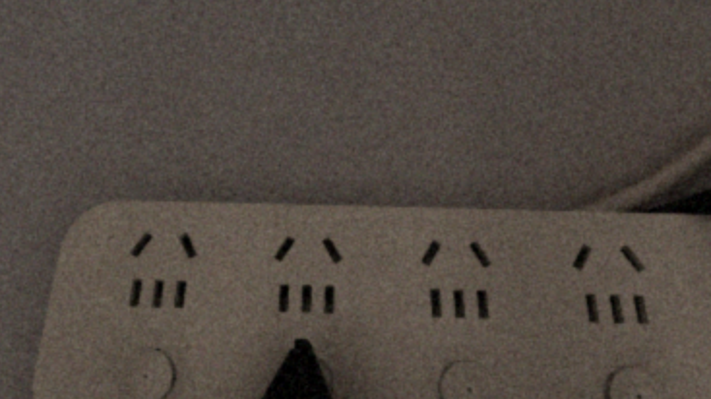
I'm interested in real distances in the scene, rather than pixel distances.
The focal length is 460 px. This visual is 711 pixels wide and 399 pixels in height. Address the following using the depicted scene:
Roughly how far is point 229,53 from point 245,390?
13.8cm

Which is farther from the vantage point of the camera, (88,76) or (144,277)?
(88,76)

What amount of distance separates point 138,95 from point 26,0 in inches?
3.01

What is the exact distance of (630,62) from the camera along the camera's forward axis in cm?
20.6

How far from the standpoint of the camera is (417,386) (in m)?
0.121

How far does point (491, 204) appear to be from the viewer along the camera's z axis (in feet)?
0.580

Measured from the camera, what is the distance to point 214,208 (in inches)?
5.28

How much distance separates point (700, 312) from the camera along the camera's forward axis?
0.135 meters

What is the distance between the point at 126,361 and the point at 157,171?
8.0 centimetres

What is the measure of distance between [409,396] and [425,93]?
119 mm

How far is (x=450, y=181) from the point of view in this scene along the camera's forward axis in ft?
0.587

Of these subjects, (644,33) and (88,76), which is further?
(644,33)

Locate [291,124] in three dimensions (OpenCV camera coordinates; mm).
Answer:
(-27, -29, 183)

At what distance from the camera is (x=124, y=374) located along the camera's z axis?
0.112 meters

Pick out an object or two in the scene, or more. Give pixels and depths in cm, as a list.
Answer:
- white power strip (648, 357): 12.9 cm

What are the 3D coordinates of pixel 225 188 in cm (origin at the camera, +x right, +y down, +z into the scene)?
(-5.0, -0.4, 17.0)

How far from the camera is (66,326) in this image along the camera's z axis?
0.385ft

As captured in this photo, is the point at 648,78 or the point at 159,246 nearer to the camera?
the point at 159,246
